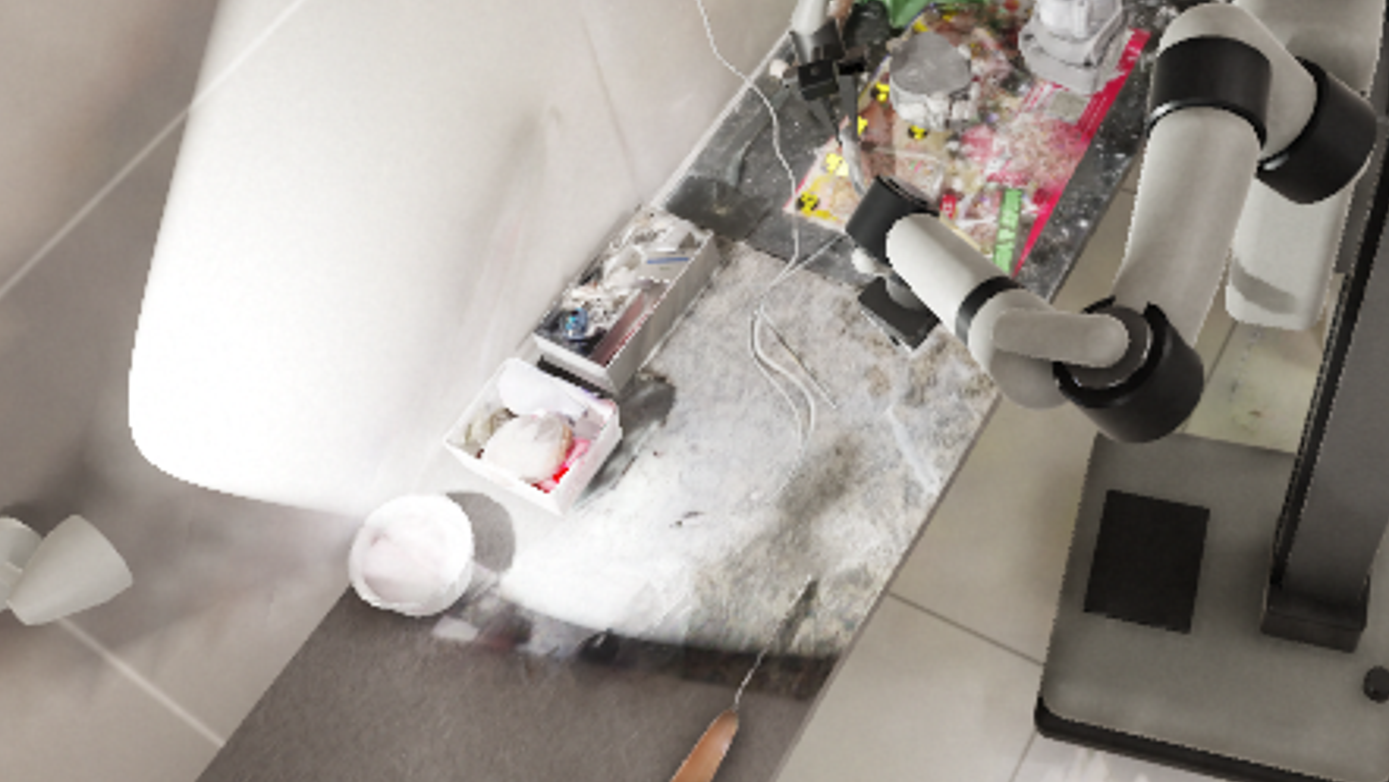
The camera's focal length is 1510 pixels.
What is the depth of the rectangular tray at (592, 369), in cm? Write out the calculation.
True span ≈ 21.8 cm
Edge pixels: (568, 370), (688, 221)
Span in the image = √((688 - 568)² + (370 - 221)²) = 191 px
Depth = focal length × true span / span in the image = 1510 × 21.8 / 191 = 172.3 cm
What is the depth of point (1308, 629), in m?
2.024
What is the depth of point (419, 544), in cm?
150.8
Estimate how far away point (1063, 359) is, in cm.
103.0
